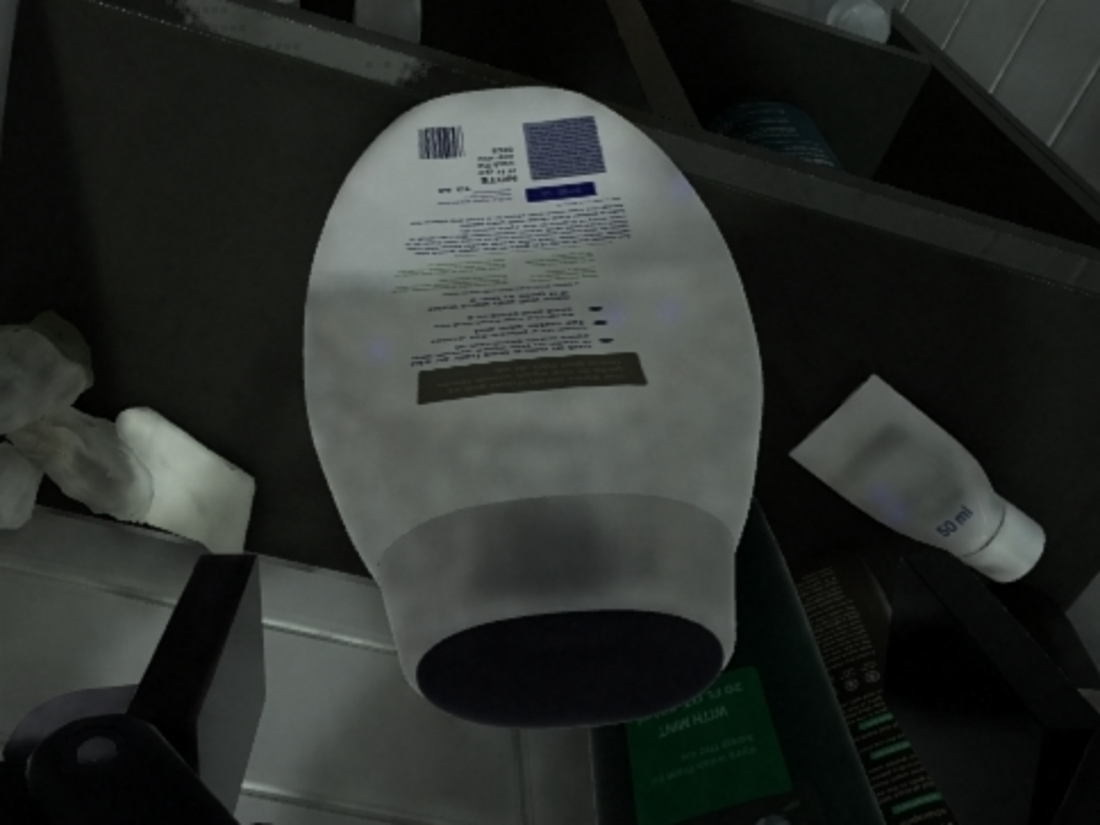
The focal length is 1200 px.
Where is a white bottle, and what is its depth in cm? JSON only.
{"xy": [437, 267], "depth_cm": 30.7}
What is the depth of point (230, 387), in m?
0.436
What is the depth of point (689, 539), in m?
0.208
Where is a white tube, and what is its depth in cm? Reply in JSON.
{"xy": [857, 442], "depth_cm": 44.4}
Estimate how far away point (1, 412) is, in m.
0.382
